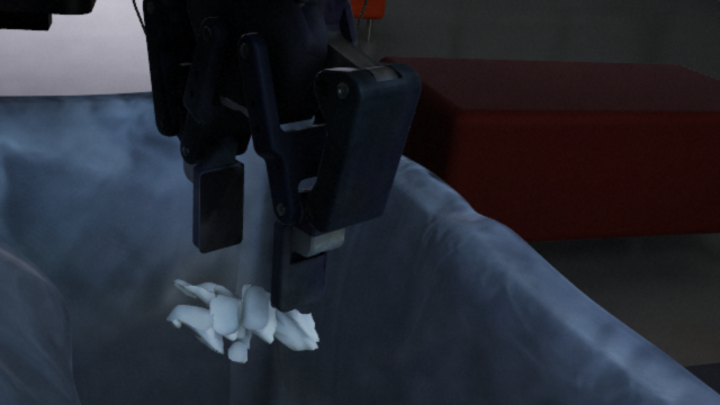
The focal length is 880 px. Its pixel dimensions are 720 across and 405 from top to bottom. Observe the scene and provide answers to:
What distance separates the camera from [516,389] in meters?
0.369

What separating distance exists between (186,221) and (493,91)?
60.80 inches

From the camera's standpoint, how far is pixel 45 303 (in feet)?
1.313

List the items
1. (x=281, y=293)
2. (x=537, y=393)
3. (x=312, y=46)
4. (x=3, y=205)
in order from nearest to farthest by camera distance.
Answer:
(x=312, y=46)
(x=281, y=293)
(x=537, y=393)
(x=3, y=205)

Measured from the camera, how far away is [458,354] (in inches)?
15.89

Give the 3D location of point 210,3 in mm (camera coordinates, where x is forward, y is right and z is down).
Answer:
(326, -55, -73)

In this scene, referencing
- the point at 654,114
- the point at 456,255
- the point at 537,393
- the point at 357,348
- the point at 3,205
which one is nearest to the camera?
the point at 537,393

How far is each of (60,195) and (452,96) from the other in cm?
148.3

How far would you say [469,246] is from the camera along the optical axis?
1.392 feet

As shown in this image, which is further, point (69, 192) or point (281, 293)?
point (69, 192)

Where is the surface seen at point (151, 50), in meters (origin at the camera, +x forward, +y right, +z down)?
(0.363, -0.086, -0.063)

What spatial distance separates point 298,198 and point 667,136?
1.872 meters

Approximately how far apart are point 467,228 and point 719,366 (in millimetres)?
1615

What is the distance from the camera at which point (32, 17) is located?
764 mm

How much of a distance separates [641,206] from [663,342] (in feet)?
1.111

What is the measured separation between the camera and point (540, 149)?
1932 millimetres

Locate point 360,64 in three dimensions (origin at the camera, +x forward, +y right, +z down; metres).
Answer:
(0.282, 0.000, -0.044)

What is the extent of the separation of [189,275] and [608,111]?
1573 mm

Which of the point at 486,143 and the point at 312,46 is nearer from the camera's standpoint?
the point at 312,46

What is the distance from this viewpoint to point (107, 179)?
0.557 meters

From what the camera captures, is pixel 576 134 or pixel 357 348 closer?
pixel 357 348

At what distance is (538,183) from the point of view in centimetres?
196.7

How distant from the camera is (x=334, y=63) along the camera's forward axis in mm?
289
